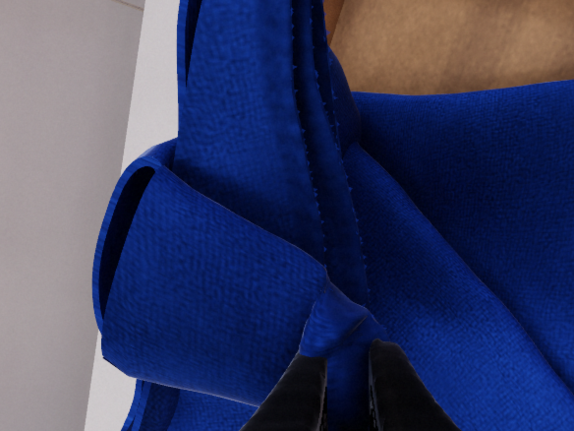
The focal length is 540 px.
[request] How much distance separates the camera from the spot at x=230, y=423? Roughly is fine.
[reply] 15 centimetres
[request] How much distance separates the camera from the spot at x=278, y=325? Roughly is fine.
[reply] 11 centimetres
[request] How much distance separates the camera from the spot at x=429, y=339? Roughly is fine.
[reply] 16 centimetres
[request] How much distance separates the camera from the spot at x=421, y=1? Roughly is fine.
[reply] 19 centimetres
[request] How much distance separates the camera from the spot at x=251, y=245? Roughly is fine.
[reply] 12 centimetres
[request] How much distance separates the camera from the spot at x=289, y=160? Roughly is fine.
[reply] 12 centimetres
